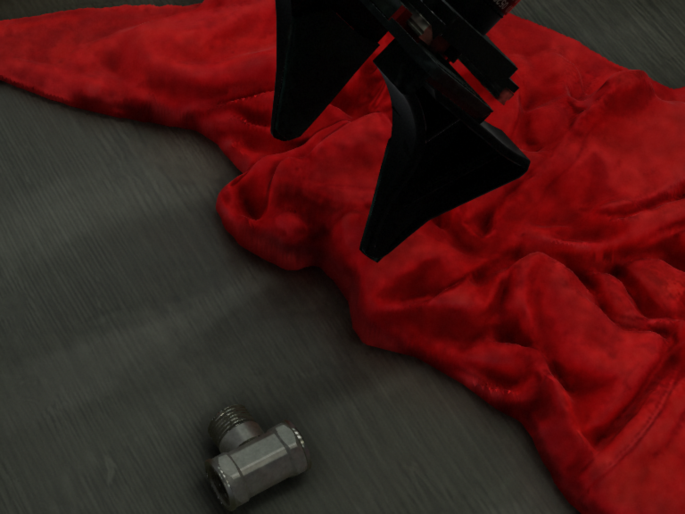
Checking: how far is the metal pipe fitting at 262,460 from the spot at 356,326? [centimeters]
9.7

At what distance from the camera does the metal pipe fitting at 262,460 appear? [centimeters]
66.4

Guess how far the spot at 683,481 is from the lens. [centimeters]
66.3

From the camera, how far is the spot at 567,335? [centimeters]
70.5

